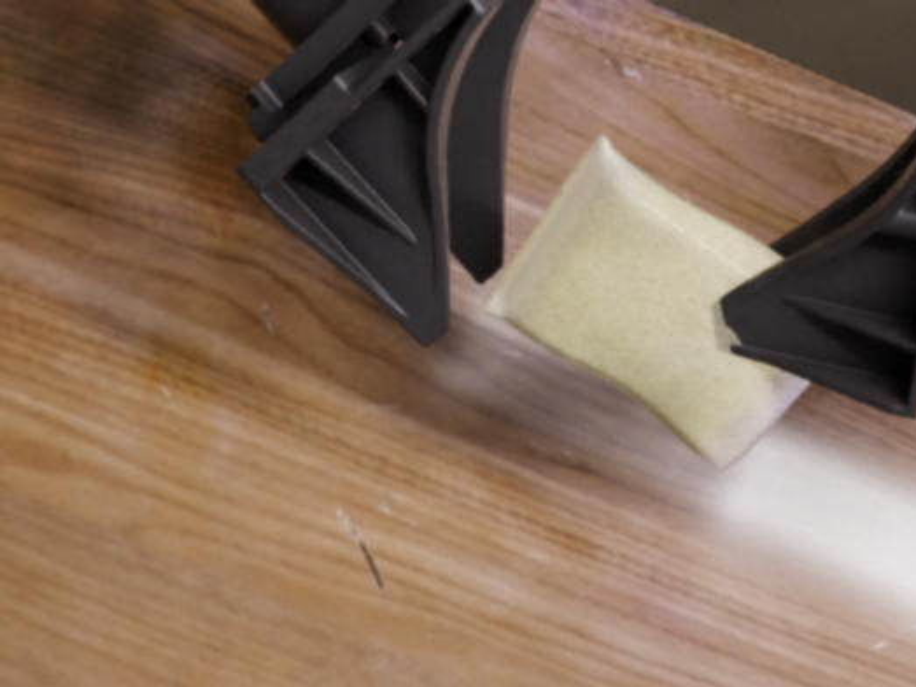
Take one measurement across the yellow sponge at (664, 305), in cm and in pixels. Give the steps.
Physical size ≈ 10.6 cm
Opposite edges: (537, 219), (799, 396)
Size in pixels = √((799 − 537)² + (396 − 219)²) = 316 px
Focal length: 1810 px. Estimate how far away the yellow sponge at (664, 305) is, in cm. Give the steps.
Distance = focal length × physical size ÷ size in pixels = 1810 × 10.6 ÷ 316 = 60.7 cm
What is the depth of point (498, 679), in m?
0.767
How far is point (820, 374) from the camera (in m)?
0.587
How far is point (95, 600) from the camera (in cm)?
76.1
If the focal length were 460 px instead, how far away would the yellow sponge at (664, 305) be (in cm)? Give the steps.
Distance = focal length × physical size ÷ size in pixels = 460 × 10.6 ÷ 316 = 15.4 cm
